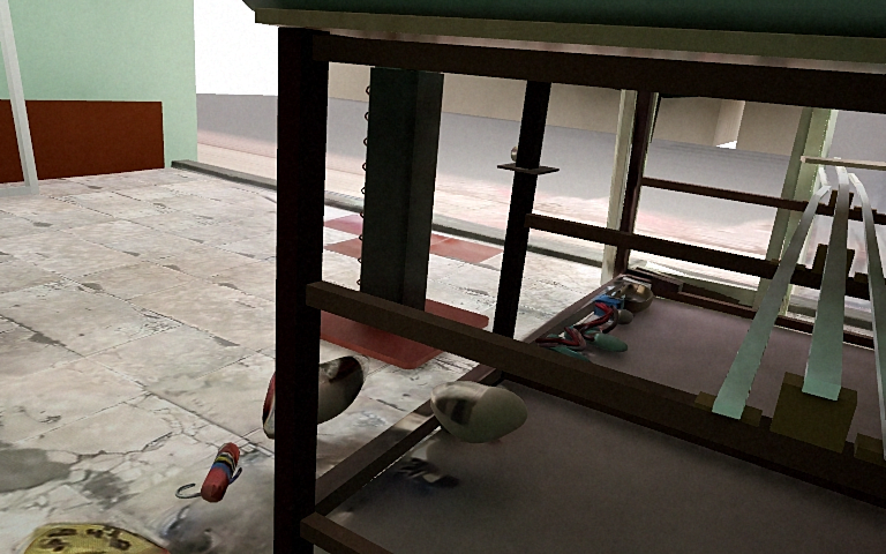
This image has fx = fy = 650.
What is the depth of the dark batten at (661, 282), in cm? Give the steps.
Physical span: about 20.7 cm
Edges: (625, 272), (681, 288)
Apparent span = sqrt((681 - 625)^2 + (288 - 272)^2) = 58 px
Distance from the camera = focal length * physical span / apparent span = 650 * 20.7 / 58 = 232.0 cm
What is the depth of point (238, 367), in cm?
168.2
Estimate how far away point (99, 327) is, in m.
1.855
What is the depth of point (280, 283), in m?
0.905
